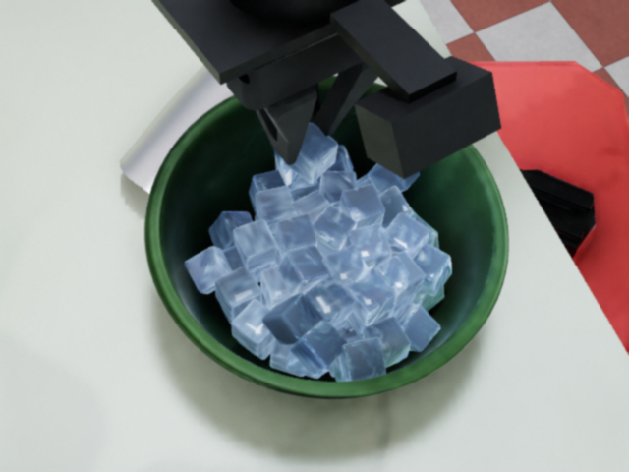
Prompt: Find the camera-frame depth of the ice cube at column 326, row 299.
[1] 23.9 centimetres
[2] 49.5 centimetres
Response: [2] 49.5 centimetres

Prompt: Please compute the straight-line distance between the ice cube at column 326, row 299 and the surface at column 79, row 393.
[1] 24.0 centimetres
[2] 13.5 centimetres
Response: [2] 13.5 centimetres

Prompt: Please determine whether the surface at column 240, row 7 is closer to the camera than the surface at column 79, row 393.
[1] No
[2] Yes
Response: [2] Yes

